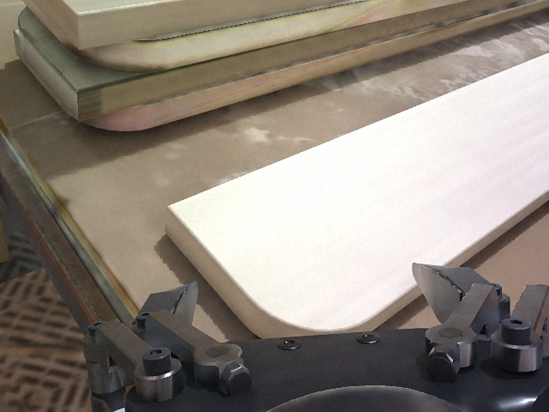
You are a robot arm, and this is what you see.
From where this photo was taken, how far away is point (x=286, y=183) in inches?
11.1 inches
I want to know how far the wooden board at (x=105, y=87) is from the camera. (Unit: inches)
11.0 inches
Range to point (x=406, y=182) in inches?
11.9 inches
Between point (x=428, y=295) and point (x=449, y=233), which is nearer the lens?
point (x=428, y=295)
